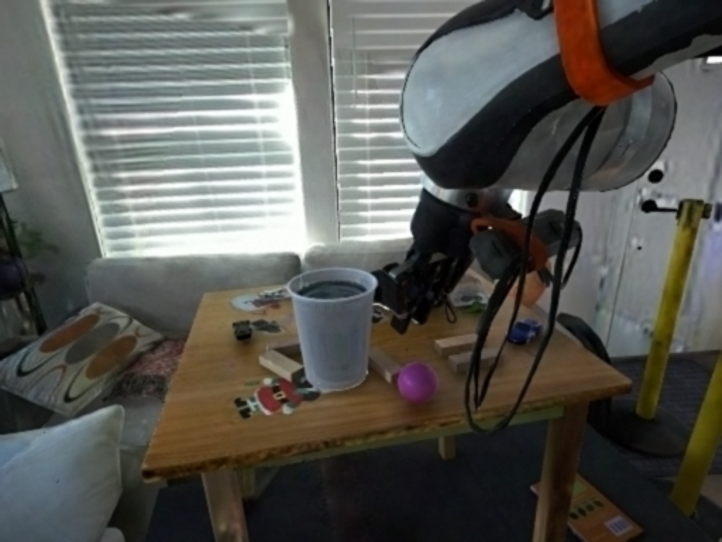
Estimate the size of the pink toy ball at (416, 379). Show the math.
True size ≈ 4.8 cm
Edge pixels: (409, 364), (427, 400)
Size in pixels = sqrt((427 - 409)^2 + (400 - 364)^2) = 40 px
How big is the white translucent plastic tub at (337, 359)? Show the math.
True size ≈ 16.9 cm
Edge pixels: (332, 268), (332, 390)
Size in pixels = 390 - 268 = 122 px
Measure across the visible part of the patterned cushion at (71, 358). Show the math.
True size ≈ 45.4 cm
Edge pixels: (25, 399), (125, 311)
Size in pixels = sqrt((125 - 25)^2 + (399 - 311)^2) = 133 px
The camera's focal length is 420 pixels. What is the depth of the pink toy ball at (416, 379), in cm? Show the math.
Distance from the camera = focal length * true size / size in pixels = 420 * 4.8 / 40 = 50.4 cm
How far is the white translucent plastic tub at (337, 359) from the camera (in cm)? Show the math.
Distance from the camera = focal length * true size / size in pixels = 420 * 16.9 / 122 = 58.2 cm
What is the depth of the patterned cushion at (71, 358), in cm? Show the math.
Distance from the camera = focal length * true size / size in pixels = 420 * 45.4 / 133 = 143.4 cm
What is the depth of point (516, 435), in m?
1.21
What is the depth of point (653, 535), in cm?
91.4
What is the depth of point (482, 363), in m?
0.59
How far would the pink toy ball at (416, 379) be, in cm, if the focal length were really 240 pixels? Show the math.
Distance from the camera = focal length * true size / size in pixels = 240 * 4.8 / 40 = 28.8 cm
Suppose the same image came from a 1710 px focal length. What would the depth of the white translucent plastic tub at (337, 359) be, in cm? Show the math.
Distance from the camera = focal length * true size / size in pixels = 1710 * 16.9 / 122 = 236.9 cm
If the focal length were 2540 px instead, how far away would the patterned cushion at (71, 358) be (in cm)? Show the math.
Distance from the camera = focal length * true size / size in pixels = 2540 * 45.4 / 133 = 867.0 cm
